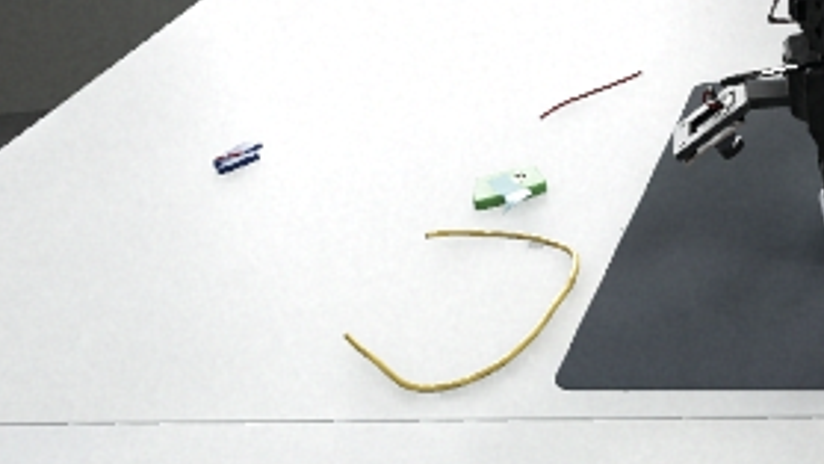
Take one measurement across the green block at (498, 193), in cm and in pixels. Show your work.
Actual size: about 5.0 cm
Edges: (472, 201), (545, 180)
Apparent size = sqrt((545 - 472)^2 + (201 - 180)^2) = 76 px
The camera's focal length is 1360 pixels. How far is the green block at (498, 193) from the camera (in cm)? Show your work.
Depth = focal length * actual size / apparent size = 1360 * 5.0 / 76 = 89.5 cm
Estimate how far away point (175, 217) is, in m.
0.960
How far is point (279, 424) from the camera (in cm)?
68.7
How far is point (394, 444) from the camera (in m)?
0.653
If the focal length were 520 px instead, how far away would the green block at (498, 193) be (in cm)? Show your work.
Depth = focal length * actual size / apparent size = 520 * 5.0 / 76 = 34.2 cm
